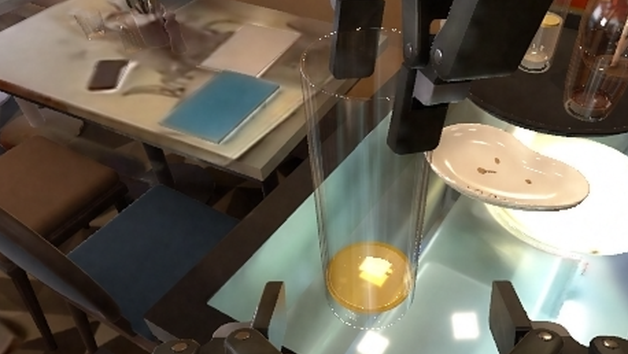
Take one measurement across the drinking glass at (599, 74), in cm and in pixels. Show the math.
Physical size ≈ 7.9 cm
Edge pixels: (570, 60), (626, 88)
Size in pixels = √((626 − 570)² + (88 − 60)²) = 63 px
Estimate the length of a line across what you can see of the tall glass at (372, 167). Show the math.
Physical size ≈ 16.7 cm
Edge pixels: (356, 27), (390, 325)
Size in pixels = √((390 − 356)² + (325 − 27)²) = 300 px
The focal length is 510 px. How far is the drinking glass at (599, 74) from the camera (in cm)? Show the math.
Distance from the camera = focal length × physical size / size in pixels = 510 × 7.9 / 63 = 64.0 cm
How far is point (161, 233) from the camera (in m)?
1.553
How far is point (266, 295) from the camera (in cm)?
19.1
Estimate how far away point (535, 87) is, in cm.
75.9
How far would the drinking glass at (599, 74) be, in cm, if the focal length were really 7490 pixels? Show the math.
Distance from the camera = focal length × physical size / size in pixels = 7490 × 7.9 / 63 = 939.2 cm
